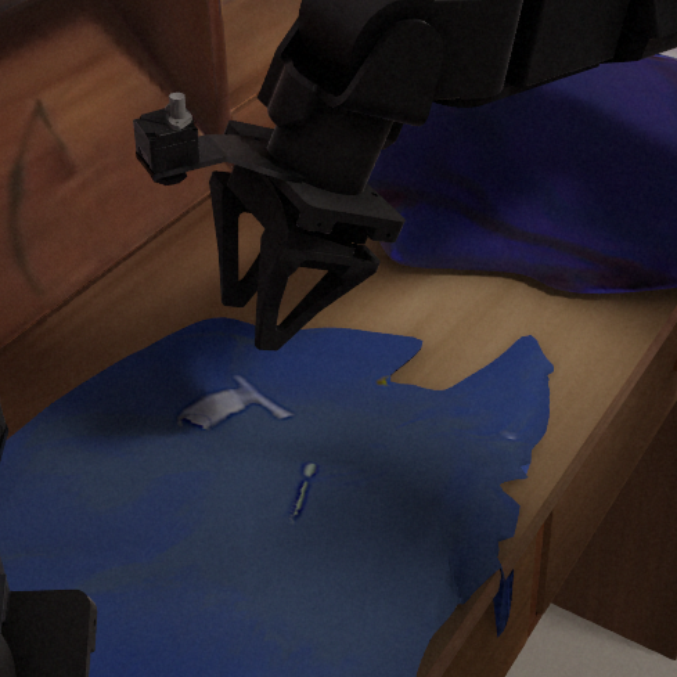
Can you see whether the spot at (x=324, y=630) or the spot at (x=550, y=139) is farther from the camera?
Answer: The spot at (x=550, y=139)
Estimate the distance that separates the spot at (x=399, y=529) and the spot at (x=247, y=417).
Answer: 13.0 centimetres
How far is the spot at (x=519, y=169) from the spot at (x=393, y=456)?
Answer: 27.6 centimetres
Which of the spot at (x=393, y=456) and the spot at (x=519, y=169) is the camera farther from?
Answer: The spot at (x=519, y=169)
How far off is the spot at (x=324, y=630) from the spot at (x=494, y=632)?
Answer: 16.0 centimetres
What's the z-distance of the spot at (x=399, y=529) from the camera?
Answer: 66.1 centimetres
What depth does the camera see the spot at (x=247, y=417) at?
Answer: 73.8 centimetres
